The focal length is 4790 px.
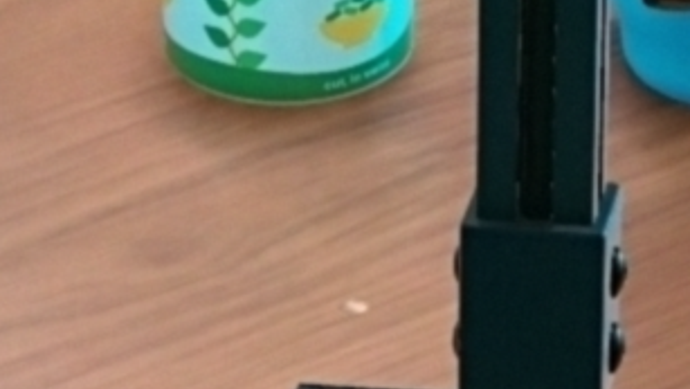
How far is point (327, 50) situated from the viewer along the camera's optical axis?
117.7 centimetres

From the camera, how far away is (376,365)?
3.569 ft

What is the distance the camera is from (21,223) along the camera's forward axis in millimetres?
1141

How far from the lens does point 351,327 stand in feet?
3.613

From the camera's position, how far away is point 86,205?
3.763 feet

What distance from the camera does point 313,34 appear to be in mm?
1173

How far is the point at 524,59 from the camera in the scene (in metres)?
0.803

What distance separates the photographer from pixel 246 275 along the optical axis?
44.10 inches

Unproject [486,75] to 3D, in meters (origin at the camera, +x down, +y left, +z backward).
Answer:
(-0.020, -0.024, -0.799)

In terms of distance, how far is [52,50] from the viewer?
120.9 cm
